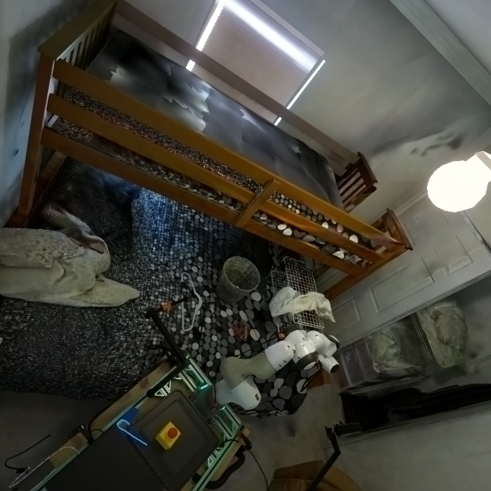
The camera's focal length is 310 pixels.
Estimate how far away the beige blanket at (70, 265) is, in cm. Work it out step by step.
Physical span ≈ 44.6 cm
Edge pixels: (70, 227), (70, 306)
Span in the image = 306 - 227 = 79 px
Depth = focal length * physical span / span in the image = 310 * 44.6 / 79 = 175.0 cm
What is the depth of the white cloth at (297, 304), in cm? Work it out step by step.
Physical span ≈ 42.3 cm
Edge pixels: (271, 299), (331, 312)
Span in the image = sqrt((331 - 271)^2 + (312 - 299)^2) = 61 px
Depth = focal length * physical span / span in the image = 310 * 42.3 / 61 = 215.0 cm
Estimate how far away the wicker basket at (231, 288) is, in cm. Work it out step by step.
Physical span ≈ 34.2 cm
Edge pixels: (231, 303), (246, 259)
Span in the image = sqrt((246 - 231)^2 + (303 - 259)^2) = 46 px
Depth = focal length * physical span / span in the image = 310 * 34.2 / 46 = 230.5 cm
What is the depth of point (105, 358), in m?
1.735
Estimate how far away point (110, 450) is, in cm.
120.9
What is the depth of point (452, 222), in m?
2.606
